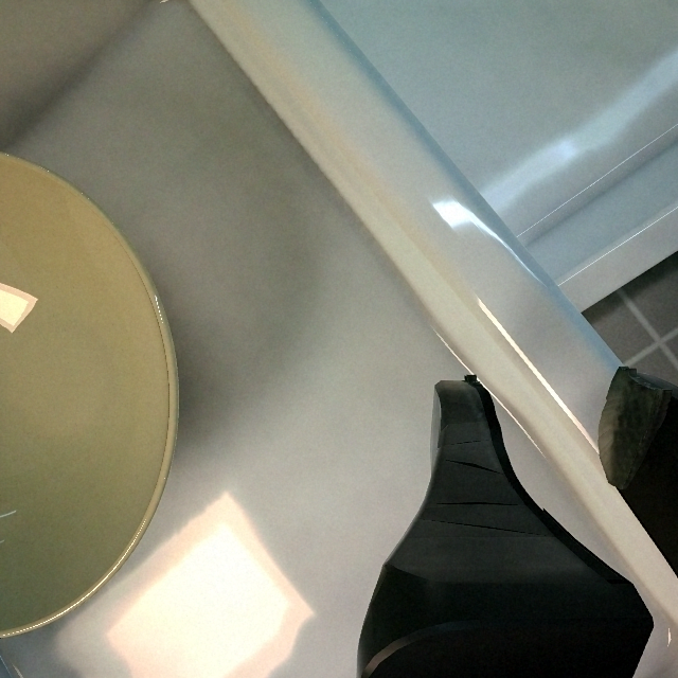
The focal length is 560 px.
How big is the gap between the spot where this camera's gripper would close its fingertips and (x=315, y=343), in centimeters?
19.2

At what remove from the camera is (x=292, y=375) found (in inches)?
12.19

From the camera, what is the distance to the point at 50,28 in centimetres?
29.7

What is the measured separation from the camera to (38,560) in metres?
0.280

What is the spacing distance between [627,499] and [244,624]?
261mm

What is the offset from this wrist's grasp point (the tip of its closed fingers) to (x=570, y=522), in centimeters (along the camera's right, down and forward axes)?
(7.2, 7.8, 15.9)

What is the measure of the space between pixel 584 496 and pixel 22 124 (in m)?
0.371

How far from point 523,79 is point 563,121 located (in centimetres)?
2.9

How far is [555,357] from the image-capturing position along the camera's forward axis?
146 mm

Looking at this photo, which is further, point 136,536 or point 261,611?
point 261,611

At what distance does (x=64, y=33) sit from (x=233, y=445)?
0.243 m

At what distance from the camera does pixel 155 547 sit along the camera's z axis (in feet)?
1.071

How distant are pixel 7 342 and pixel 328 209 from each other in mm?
203

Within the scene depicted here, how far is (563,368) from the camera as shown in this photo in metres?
0.145

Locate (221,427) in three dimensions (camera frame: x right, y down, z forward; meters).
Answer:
(-0.066, 0.050, 0.318)

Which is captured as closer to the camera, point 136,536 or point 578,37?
point 136,536

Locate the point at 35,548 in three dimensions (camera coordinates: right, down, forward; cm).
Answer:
(-15.5, 10.7, 28.8)

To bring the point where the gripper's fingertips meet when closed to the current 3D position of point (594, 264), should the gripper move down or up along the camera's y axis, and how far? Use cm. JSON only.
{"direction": "up", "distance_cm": 4.1}

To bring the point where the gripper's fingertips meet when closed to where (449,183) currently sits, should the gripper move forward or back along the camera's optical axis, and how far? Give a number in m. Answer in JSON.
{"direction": "forward", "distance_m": 0.027}

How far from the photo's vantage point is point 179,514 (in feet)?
1.060

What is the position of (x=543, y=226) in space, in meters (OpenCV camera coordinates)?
(0.104, -0.057, 0.286)

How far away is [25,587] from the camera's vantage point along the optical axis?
0.268 m

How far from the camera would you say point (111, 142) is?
0.329 m

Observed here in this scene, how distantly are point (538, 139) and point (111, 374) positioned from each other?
26.3 centimetres

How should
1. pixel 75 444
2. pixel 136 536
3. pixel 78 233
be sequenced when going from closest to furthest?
pixel 136 536, pixel 78 233, pixel 75 444

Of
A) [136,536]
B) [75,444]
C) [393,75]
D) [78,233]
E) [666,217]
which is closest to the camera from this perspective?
[666,217]
